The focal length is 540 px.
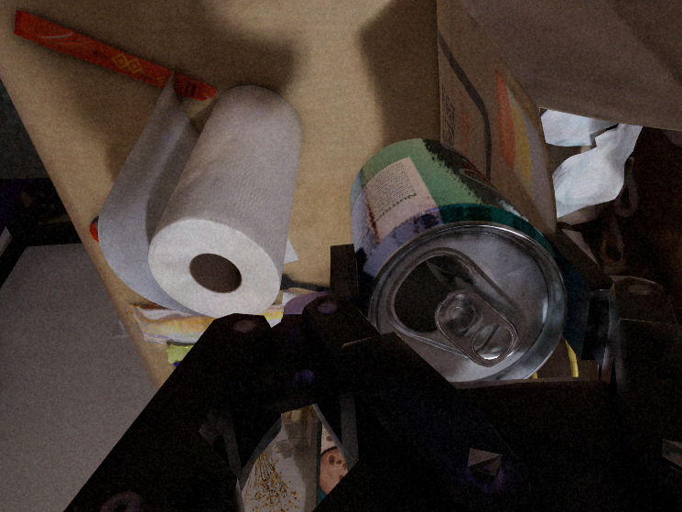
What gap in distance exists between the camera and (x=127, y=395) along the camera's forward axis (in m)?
1.19

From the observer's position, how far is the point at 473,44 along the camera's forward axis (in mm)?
397

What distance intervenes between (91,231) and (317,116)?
1.203 ft

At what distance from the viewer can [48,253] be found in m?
1.64

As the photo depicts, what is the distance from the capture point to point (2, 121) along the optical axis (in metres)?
0.97

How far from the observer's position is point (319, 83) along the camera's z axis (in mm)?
637

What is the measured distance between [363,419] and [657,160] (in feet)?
1.87

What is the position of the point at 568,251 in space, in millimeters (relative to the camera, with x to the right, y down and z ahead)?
(62, -1, 145)

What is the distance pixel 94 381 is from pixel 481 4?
3.818ft

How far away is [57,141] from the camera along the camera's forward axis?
27.02 inches

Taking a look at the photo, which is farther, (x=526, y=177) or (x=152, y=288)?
(x=152, y=288)

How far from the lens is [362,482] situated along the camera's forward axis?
79 millimetres

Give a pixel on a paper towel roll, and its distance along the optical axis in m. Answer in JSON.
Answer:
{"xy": [183, 230], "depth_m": 0.426}

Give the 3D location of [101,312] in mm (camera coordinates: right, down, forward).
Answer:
(-629, 149, 1411)

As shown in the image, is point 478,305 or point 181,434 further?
point 478,305

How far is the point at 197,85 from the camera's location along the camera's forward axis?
636mm

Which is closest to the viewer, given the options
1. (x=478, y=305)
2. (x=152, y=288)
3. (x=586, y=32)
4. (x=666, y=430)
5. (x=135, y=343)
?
(x=666, y=430)

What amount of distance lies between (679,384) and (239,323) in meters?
0.08
